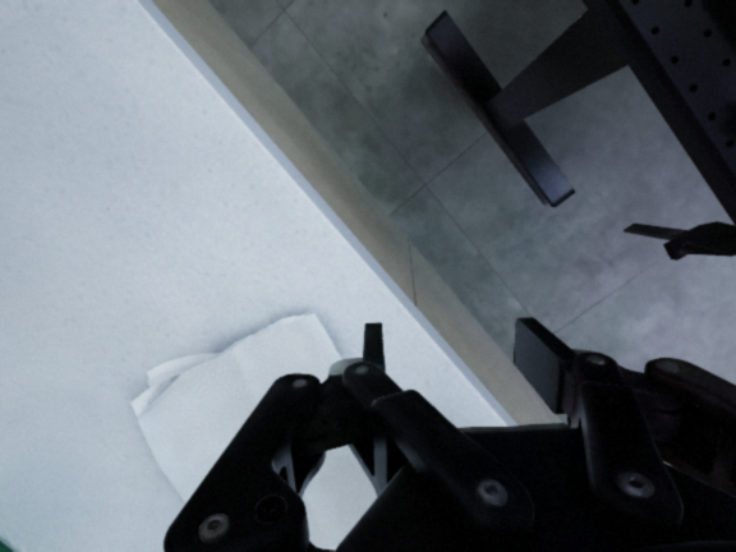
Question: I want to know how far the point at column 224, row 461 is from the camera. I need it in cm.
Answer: About 8.4 centimetres

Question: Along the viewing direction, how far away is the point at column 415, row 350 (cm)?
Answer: About 32.3 centimetres

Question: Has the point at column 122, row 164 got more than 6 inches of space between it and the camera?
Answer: Yes

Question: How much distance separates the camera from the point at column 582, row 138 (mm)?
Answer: About 1059 millimetres

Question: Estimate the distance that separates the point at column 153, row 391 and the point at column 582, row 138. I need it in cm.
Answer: About 114.6 centimetres

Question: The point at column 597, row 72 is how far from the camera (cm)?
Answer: About 52.3 centimetres

